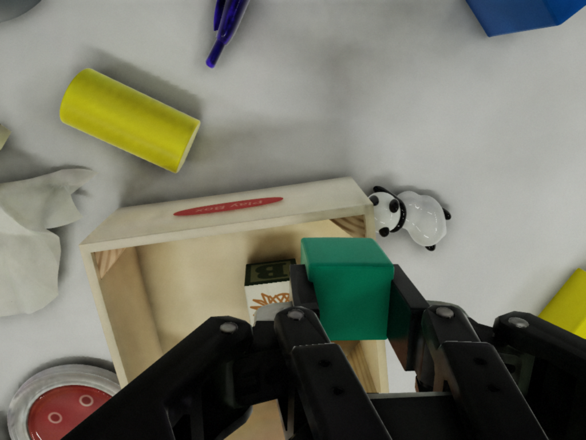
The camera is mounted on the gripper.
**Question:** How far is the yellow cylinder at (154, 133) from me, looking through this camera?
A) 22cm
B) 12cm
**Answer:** A

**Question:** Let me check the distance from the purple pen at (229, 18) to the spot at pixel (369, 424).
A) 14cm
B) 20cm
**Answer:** B

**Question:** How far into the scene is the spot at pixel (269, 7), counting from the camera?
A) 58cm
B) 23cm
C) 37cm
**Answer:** B

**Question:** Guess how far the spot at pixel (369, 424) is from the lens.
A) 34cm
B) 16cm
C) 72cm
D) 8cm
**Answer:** D

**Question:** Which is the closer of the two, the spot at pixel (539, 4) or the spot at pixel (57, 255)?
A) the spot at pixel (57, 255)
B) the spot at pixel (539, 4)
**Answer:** B

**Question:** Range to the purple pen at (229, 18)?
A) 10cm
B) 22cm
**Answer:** B

